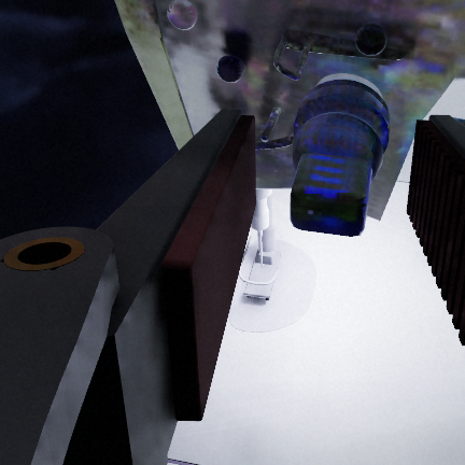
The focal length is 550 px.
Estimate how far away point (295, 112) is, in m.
0.160
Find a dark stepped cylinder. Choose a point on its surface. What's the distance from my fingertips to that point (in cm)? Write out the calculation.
Where the fingertips would meet: at (333, 166), depth ≈ 12.1 cm
Dark stepped cylinder: at (339, 184), depth ≈ 11.7 cm
Forward = object depth − fingertip depth = 11.7 − 12.1 = -0.4 cm
Right of the fingertips ≈ 0.1 cm
Down from the fingertips ≈ 0.4 cm
Straight-line distance = √(forward² + right² + down²) = √((-0.4)² + 0.1² + 0.4²) = 0.6 cm
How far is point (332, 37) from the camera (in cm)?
13.2
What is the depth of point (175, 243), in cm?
5.9
